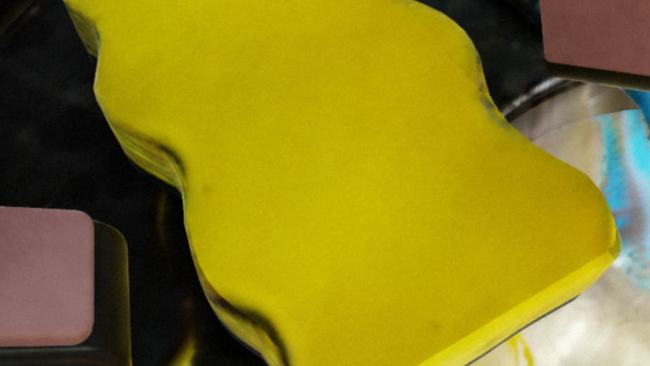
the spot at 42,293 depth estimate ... 3.7 in
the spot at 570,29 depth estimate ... 5.1 in
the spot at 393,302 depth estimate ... 4.5 in
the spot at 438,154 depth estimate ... 5.1 in
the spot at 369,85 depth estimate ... 5.4 in
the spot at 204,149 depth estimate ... 5.1 in
